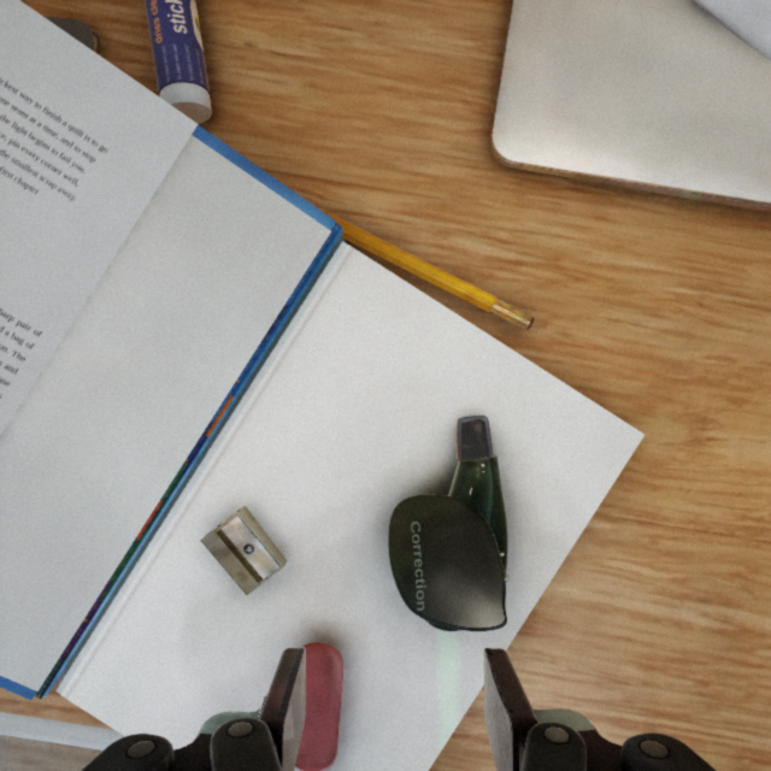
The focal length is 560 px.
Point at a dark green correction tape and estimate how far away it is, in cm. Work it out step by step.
Location: (448, 539)
Edge pixels: (389, 525), (507, 522)
Apparent span = sqrt((507 - 389)^2 + (525 - 522)^2) = 118 px
True span: about 4.7 cm
Distance from the camera = focal length * true span / apparent span = 560 * 4.7 / 118 = 22.3 cm
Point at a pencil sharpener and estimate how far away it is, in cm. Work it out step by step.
Location: (242, 564)
Edge pixels: (222, 522), (266, 579)
Apparent span = sqrt((266 - 222)^2 + (579 - 522)^2) = 72 px
True span: about 3.0 cm
Distance from the camera = focal length * true span / apparent span = 560 * 3.0 / 72 = 23.3 cm
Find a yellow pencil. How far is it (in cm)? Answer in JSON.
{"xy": [446, 281], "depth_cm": 25.6}
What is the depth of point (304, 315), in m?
0.234
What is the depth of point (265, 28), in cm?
26.3
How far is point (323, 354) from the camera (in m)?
0.234
